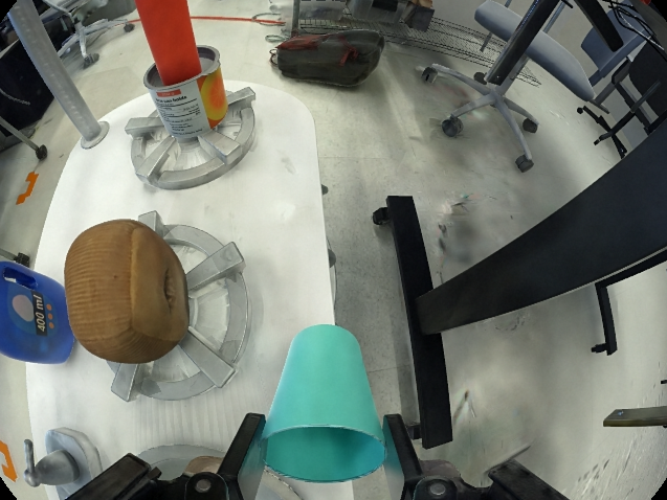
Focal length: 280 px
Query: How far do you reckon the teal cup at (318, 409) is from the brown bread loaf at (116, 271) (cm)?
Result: 10
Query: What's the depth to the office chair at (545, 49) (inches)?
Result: 20
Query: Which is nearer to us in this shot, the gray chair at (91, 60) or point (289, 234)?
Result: point (289, 234)
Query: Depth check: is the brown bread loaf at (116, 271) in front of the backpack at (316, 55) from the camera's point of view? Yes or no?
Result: Yes
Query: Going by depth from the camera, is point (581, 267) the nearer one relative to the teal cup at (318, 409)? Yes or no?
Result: No
